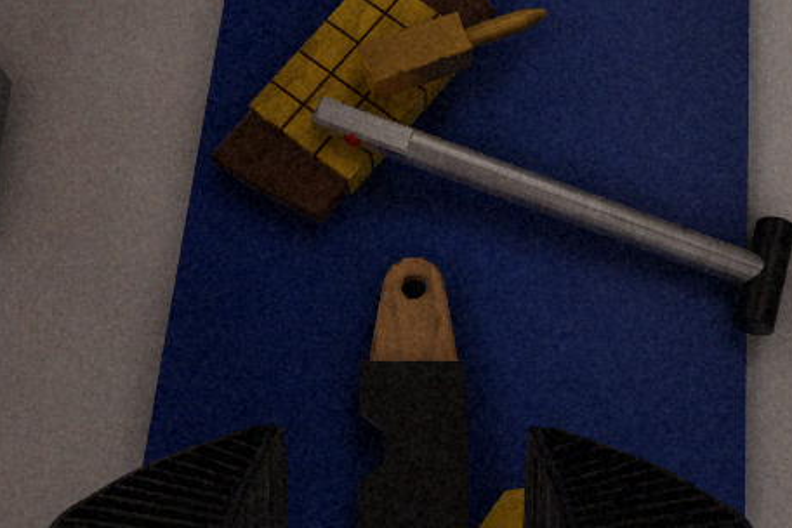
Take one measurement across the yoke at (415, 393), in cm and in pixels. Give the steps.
Real size ≈ 2.2 cm
Opposite edges: (359, 393), (465, 393)
Size in pixels = 465 - 359 = 106 px
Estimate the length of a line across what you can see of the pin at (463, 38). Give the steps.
Real size ≈ 4.5 cm
Opposite edges: (363, 73), (544, 11)
Size in pixels = √((544 - 363)² + (73 - 11)²) = 191 px
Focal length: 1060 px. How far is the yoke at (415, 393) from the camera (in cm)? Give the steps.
Distance from the camera = focal length × real size / size in pixels = 1060 × 2.2 / 106 = 22.0 cm
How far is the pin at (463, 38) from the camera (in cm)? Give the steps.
Distance from the camera = focal length × real size / size in pixels = 1060 × 4.5 / 191 = 25.0 cm
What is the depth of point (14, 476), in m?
0.232
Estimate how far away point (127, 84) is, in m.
0.260
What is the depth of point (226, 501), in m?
0.150
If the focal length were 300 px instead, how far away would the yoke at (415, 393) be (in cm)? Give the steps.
Distance from the camera = focal length × real size / size in pixels = 300 × 2.2 / 106 = 6.2 cm
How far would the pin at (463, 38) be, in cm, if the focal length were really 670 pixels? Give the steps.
Distance from the camera = focal length × real size / size in pixels = 670 × 4.5 / 191 = 15.8 cm
